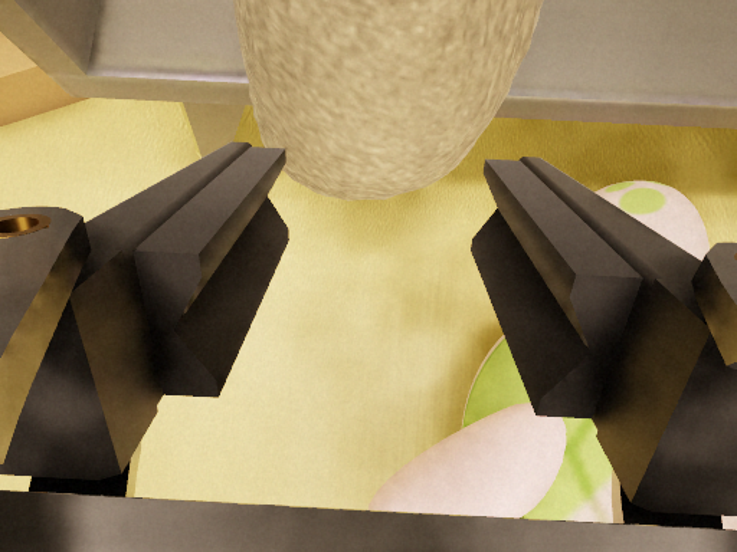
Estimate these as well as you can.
- What's the 3D distance the point at x=454, y=505 to the point at x=683, y=235? Answer in cm.
= 17.1
- What's the 3D distance the point at x=573, y=505 to the point at x=451, y=29? Answer in cm.
= 17.2
- What's the 3D distance the point at x=497, y=443 to the point at x=733, y=541? Answer in cm.
= 16.6
- So how far away from us is the point at x=683, y=235 in this picture? Answer in cm.
= 22.9
- Find out if the point at x=497, y=443 is farther than 8.2 centimetres from the camera
Yes or no?
= yes
